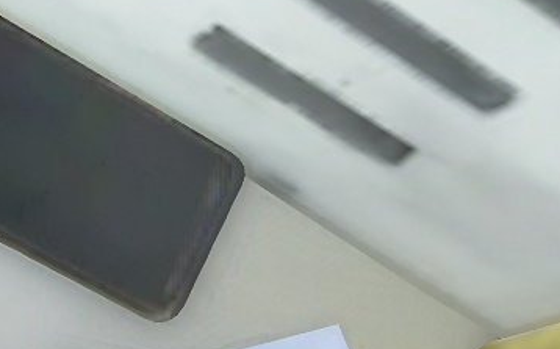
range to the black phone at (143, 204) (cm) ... 56
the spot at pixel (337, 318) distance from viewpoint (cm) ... 60
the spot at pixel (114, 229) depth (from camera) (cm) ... 55
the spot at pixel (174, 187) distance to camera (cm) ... 57
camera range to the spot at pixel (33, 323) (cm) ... 53
